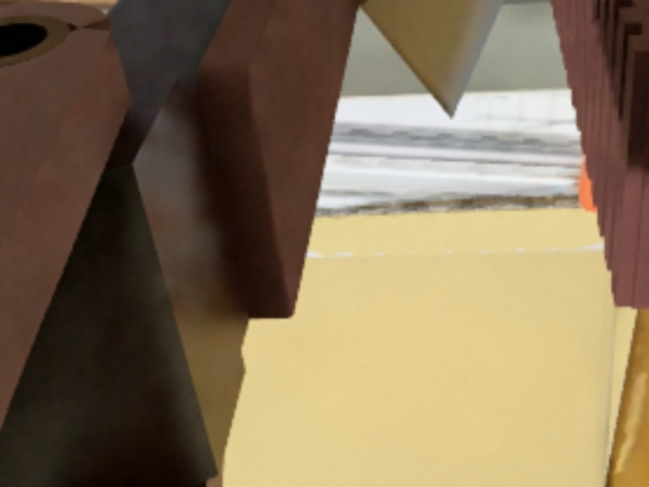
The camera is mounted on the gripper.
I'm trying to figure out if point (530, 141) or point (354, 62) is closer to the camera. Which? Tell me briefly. Point (354, 62), I think.
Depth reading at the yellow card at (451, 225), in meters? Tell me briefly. About 0.318m from the camera.
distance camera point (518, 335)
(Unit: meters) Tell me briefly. About 0.349m.
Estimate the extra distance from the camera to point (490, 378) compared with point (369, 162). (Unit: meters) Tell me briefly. by 0.050m
